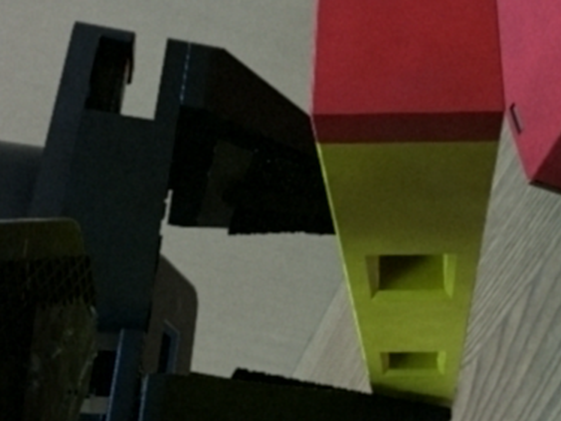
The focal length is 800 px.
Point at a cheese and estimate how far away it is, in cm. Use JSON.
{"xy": [406, 47], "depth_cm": 8.5}
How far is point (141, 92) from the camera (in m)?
0.63
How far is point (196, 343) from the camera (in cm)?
81.6
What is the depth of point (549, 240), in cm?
41.6
